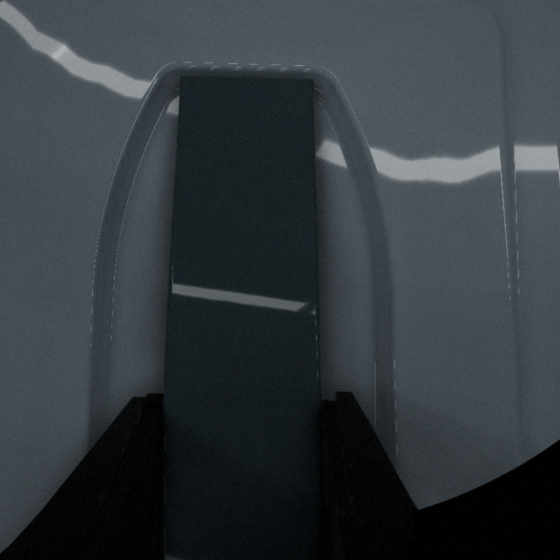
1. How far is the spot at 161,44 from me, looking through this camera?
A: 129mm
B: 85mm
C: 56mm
A
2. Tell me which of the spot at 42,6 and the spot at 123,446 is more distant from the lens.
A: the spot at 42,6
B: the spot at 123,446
A
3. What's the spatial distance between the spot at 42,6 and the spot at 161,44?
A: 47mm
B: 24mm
B
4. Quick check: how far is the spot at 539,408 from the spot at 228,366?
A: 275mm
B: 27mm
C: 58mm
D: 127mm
C
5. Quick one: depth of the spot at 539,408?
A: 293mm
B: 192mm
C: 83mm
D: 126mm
D
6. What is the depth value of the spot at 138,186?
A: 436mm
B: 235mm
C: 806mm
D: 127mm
D
